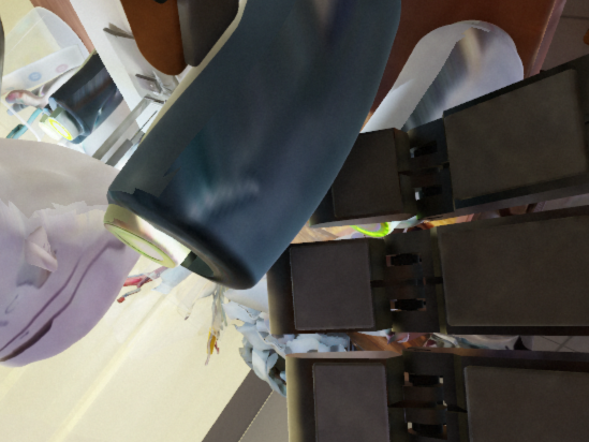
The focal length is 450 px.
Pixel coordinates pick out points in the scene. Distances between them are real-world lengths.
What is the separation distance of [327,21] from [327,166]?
0.037 m

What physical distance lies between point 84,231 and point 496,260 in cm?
16.7

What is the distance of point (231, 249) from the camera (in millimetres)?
108

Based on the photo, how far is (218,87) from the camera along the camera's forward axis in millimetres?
118

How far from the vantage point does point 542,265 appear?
0.127 metres

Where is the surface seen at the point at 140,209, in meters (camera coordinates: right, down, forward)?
(-0.041, -0.003, 0.107)

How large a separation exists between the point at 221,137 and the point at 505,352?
0.327ft

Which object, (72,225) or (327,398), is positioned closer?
(327,398)

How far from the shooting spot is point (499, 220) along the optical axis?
0.135 metres

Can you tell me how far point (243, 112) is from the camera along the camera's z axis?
0.374 feet

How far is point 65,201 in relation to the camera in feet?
0.615

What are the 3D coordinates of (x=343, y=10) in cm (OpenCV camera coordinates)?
(0.9, -5.4, 13.0)

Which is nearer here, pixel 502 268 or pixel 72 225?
pixel 502 268

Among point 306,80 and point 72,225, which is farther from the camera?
point 72,225

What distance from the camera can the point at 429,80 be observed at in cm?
24.7

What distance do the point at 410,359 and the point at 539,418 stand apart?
0.110ft

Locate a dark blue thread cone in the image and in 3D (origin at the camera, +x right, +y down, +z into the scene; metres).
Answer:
[192,185], at (-0.026, -0.008, 0.105)

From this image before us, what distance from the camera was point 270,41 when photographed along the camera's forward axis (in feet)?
0.404
